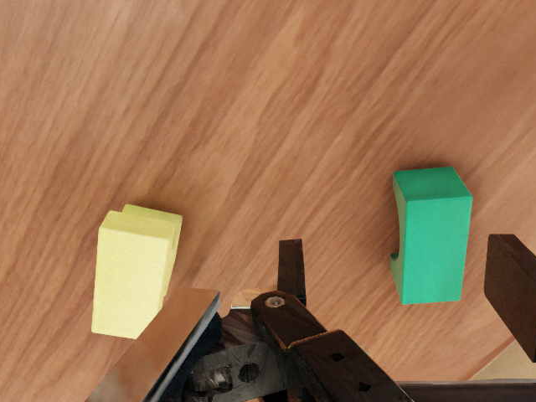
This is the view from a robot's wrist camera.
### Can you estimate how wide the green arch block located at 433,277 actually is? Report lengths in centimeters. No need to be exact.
The green arch block located at 433,277 measures 3cm across.

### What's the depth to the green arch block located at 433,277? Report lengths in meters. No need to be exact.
The distance between the lens and the green arch block located at 433,277 is 0.25m.

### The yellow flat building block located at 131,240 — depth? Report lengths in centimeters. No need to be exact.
Seen from the camera, the yellow flat building block located at 131,240 lies at a depth of 22cm.

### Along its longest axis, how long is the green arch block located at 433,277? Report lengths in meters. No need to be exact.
At its longest, the green arch block located at 433,277 measures roughly 0.07m.

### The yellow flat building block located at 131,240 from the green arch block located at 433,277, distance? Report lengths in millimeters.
Between the yellow flat building block located at 131,240 and the green arch block located at 433,277, the distance is 139mm.

